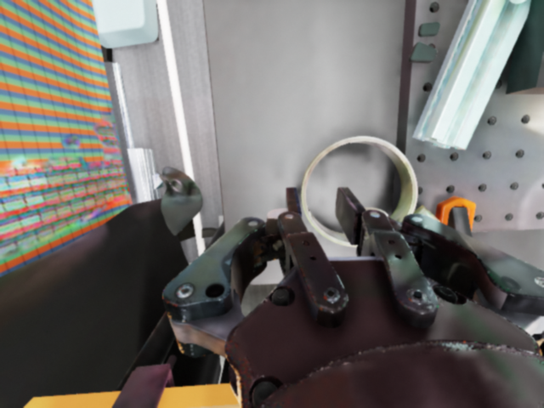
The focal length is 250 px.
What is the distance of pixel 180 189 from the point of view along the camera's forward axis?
99.3 cm

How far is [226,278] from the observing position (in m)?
0.09

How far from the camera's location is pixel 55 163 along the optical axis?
24.45 inches

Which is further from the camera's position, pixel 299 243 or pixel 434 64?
pixel 434 64

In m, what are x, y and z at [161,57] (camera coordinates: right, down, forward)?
(-0.420, -0.559, 0.948)

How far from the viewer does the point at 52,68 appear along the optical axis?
0.63 meters

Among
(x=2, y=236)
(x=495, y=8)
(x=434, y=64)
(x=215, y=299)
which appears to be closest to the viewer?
(x=215, y=299)

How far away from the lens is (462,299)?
3.29 inches

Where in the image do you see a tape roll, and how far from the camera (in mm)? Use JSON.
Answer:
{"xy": [397, 159], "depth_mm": 180}

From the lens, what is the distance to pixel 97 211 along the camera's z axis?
0.76 metres

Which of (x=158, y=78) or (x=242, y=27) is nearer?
(x=242, y=27)

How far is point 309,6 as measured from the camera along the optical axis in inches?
7.07

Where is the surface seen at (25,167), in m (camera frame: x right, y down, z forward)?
(-0.541, -0.081, 0.546)

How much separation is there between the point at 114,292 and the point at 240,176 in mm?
610

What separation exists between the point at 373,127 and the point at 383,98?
0.074 feet

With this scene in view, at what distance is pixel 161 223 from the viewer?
3.182ft

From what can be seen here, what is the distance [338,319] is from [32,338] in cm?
59.1

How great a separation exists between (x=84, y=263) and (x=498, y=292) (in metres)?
0.71
